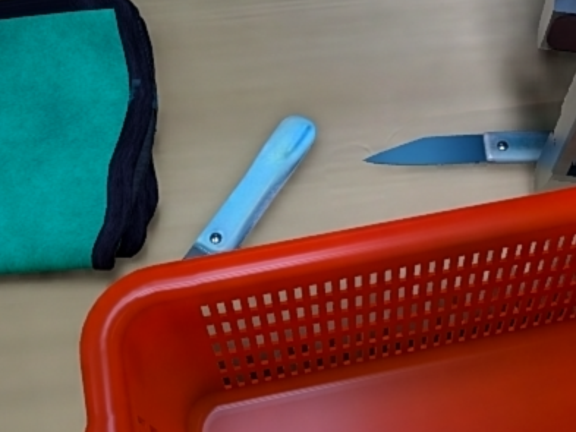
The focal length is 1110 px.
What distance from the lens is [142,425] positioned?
493 mm

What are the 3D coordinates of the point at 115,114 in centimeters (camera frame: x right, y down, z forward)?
(-9.3, -5.5, 60.5)

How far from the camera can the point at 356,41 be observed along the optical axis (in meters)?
0.671

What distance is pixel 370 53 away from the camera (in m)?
0.667

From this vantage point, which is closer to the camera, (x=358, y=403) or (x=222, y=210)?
(x=358, y=403)

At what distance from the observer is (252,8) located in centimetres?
68.0

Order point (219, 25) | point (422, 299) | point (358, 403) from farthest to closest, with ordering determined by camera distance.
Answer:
1. point (219, 25)
2. point (358, 403)
3. point (422, 299)

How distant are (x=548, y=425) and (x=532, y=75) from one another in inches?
8.42

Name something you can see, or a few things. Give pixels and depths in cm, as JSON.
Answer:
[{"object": "light blue handled knife", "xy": [254, 204], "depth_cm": 61.4}, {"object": "grey handled knife", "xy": [515, 148], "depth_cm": 63.1}, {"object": "green cloth", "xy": [21, 113], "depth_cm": 61.0}]

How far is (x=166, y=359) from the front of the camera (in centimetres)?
52.7

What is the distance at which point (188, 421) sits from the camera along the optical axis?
0.565m

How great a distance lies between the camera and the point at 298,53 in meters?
0.667

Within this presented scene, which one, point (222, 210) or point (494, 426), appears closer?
point (494, 426)

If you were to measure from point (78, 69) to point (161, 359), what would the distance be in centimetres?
18.9

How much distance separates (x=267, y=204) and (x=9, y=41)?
0.175 m

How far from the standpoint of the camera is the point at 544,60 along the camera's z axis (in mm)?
666

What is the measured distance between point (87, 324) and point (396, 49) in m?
0.280

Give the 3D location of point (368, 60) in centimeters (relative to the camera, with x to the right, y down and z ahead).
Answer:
(4.8, -9.4, 66.5)
